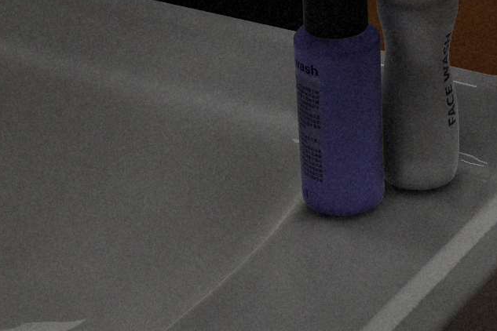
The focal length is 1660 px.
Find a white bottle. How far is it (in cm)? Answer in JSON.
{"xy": [417, 17], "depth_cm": 80.6}
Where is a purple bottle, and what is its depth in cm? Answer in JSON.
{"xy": [324, 100], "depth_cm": 80.2}
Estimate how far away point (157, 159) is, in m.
0.960
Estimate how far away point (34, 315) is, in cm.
95.2
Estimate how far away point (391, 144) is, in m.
0.844
